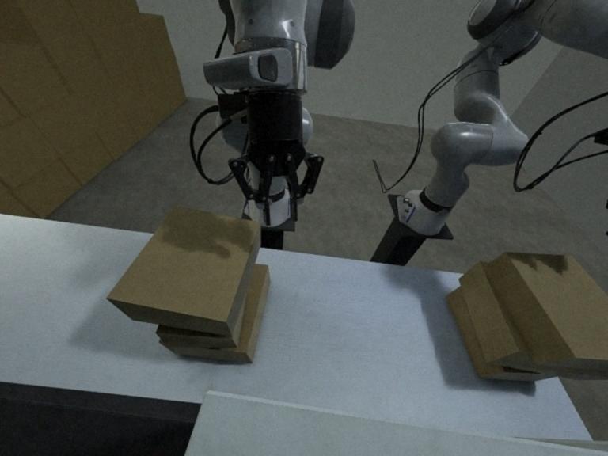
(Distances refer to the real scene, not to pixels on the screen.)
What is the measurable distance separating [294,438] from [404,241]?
96.7 cm

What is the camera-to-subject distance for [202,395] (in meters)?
0.510

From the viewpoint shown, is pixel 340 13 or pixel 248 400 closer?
pixel 248 400

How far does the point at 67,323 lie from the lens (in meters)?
0.584

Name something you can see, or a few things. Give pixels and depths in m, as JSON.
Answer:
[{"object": "brown carton", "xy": [222, 255], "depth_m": 0.437}]

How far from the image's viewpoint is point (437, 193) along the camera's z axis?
2.497ft

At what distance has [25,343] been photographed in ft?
1.796

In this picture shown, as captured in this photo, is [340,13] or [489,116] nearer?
[340,13]

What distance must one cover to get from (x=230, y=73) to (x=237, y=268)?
307mm

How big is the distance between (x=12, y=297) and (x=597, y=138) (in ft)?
4.611

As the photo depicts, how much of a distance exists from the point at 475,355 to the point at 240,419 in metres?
0.701

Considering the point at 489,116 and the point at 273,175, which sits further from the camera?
the point at 489,116

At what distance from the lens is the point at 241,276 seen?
413mm

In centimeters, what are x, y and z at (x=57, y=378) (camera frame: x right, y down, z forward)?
(-55.0, 33.5, 50.9)

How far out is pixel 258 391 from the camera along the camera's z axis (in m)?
0.524

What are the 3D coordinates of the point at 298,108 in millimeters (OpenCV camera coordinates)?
(-7, -152, 288)

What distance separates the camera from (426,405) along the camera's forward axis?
0.533 m

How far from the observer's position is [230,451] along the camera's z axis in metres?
0.128
